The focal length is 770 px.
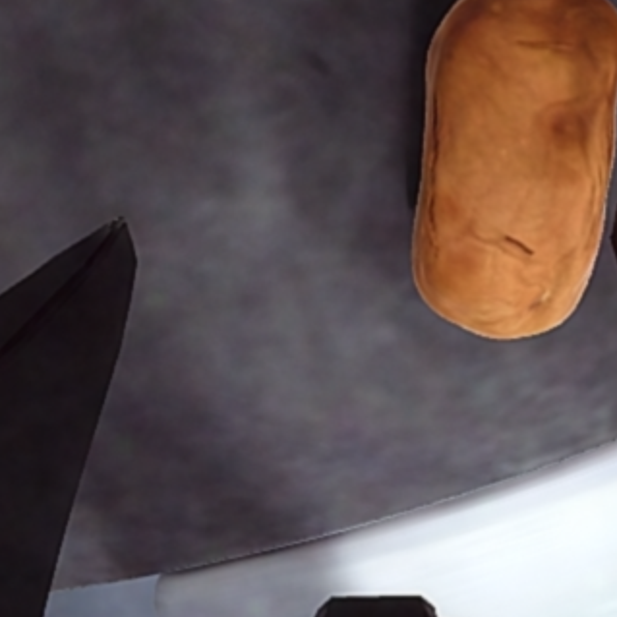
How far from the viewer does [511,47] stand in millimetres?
155

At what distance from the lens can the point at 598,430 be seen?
24.5cm

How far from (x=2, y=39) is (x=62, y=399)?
0.522ft

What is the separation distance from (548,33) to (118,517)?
23.6 centimetres

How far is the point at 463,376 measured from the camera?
24.3 centimetres

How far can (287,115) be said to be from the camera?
0.215m

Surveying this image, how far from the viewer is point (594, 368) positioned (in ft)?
0.773

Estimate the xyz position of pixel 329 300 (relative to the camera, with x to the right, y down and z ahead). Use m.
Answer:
(0.007, -0.002, 0.238)

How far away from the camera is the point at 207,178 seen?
0.745 ft

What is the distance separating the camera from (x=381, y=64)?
0.673ft

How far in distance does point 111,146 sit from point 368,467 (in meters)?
0.137

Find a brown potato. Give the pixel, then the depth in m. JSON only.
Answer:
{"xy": [480, 173], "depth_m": 0.162}

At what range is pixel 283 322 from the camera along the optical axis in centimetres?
24.4

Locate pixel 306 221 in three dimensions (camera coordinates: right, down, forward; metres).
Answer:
(-0.001, -0.026, 0.228)

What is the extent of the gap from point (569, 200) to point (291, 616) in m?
0.213
